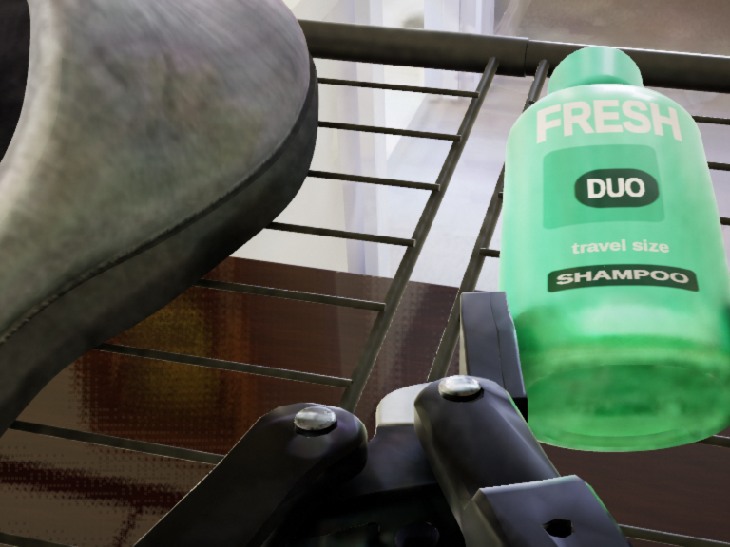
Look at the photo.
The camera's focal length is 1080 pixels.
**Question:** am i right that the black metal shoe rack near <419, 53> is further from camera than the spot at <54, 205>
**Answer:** Yes.

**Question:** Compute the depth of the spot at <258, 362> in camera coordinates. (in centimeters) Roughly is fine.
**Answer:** 48 centimeters.

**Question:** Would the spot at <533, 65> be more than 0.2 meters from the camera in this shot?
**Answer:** Yes.

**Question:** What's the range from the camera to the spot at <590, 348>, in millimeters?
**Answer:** 156 millimeters.

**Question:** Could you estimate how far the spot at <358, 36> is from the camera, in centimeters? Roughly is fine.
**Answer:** 40 centimeters.

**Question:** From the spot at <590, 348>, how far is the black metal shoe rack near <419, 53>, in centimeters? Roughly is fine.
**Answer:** 26 centimeters.

